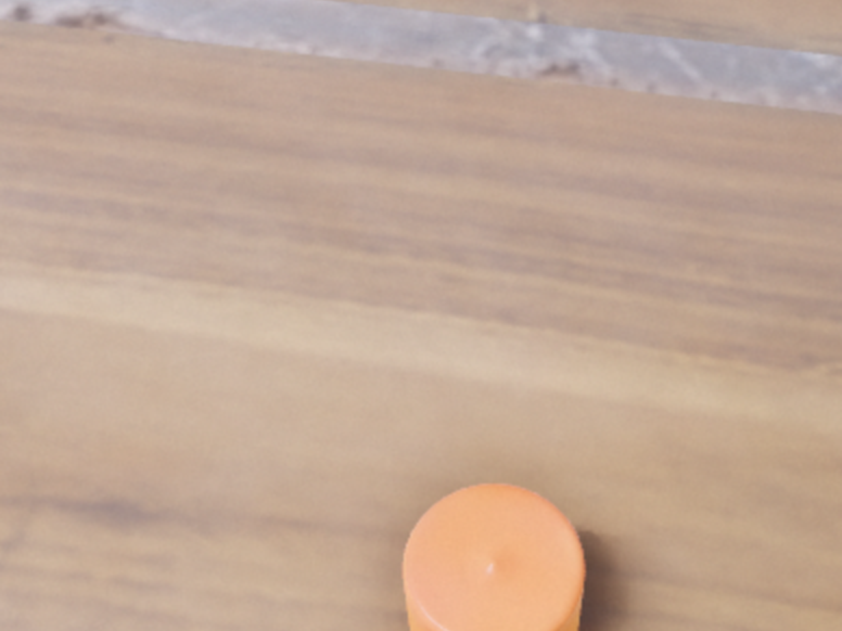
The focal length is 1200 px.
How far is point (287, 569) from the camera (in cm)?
20.1
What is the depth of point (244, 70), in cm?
26.2
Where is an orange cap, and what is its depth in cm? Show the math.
Location: (465, 571)
Opposite edges: (406, 594), (581, 594)
Size in pixels = 581 - 406 = 175 px
True size ≈ 2.5 cm
Distance from the camera = focal length · true size / size in pixels = 1200 · 2.5 / 175 = 17.1 cm
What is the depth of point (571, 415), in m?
0.22
